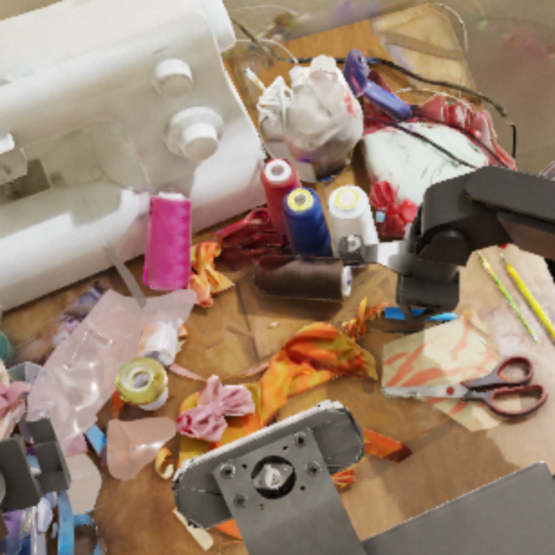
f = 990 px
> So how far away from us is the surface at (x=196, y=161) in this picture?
1248 mm
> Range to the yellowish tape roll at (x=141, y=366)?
1166 mm
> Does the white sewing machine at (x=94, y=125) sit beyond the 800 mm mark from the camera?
yes
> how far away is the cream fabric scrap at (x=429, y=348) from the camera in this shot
1167 mm
